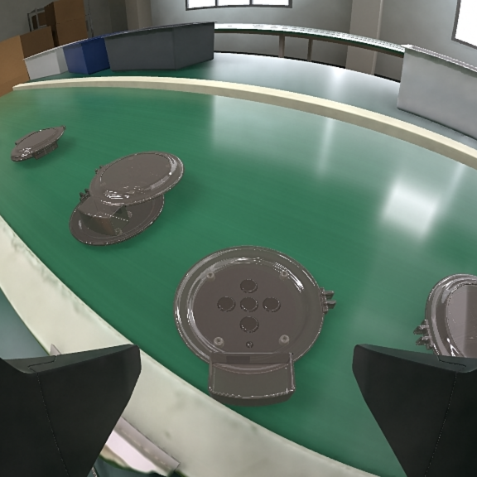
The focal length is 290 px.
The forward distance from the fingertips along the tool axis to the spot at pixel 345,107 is 12 inches.
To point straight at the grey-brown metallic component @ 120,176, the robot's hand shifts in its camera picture up.
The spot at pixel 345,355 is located 3 inches from the end effector's fingertips.
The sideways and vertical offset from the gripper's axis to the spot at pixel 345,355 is 2 inches right and 1 inch down.
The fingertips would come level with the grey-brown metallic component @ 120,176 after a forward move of 6 inches.
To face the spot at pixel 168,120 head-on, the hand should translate 5 inches left and 9 inches up.
